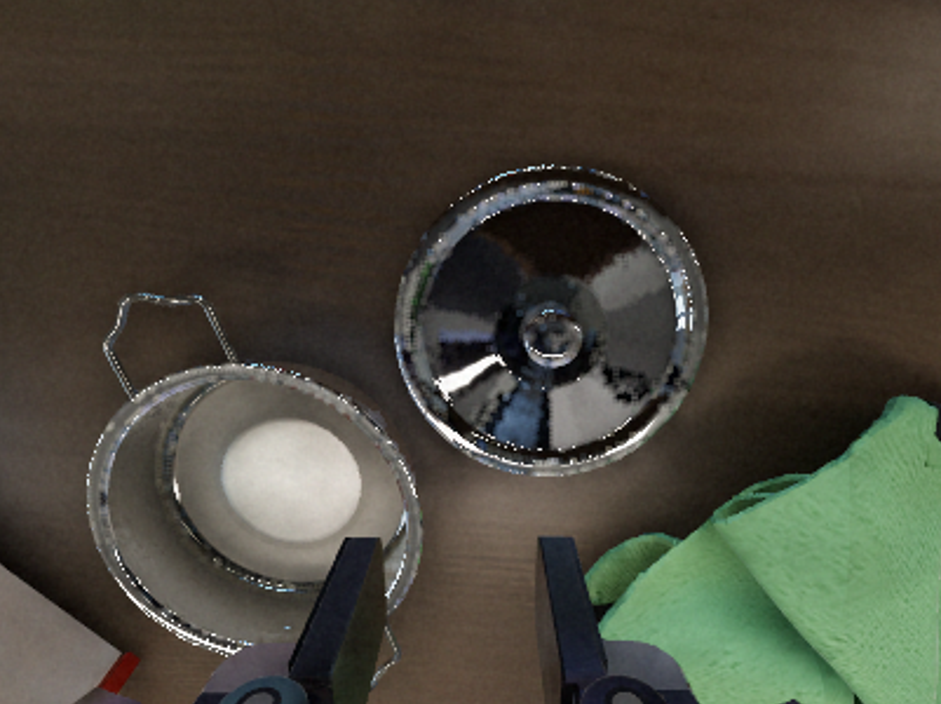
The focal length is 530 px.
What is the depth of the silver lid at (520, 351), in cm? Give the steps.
Physical span ≈ 9.8 cm
Edges: (439, 433), (664, 208)
Apparent span = √((664 - 439)² + (433 - 208)²) = 318 px
Distance = focal length · physical span / apparent span = 530 · 9.8 / 318 = 16.3 cm
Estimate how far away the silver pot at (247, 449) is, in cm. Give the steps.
Physical span ≈ 9.5 cm
Edges: (158, 623), (310, 366)
Apparent span = √((310 - 158)² + (623 - 366)²) = 299 px
Distance = focal length · physical span / apparent span = 530 · 9.5 / 299 = 16.8 cm
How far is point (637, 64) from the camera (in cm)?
14.8
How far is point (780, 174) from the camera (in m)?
0.155
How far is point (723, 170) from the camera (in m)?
0.155
